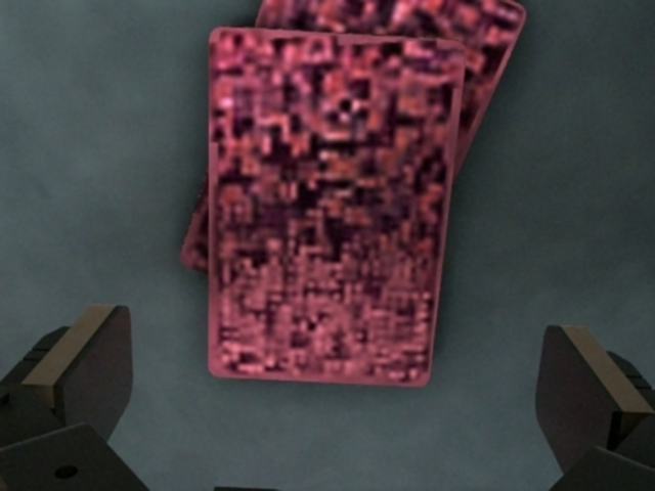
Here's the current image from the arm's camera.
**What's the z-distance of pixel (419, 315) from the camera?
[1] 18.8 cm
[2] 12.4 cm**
[1]

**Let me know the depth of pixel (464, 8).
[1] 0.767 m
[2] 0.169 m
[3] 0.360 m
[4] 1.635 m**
[2]

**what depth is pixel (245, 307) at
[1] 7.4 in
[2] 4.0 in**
[1]

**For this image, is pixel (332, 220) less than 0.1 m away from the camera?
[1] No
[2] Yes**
[1]

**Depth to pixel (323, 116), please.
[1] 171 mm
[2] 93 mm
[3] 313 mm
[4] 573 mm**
[1]

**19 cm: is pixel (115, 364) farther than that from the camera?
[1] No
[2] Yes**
[1]

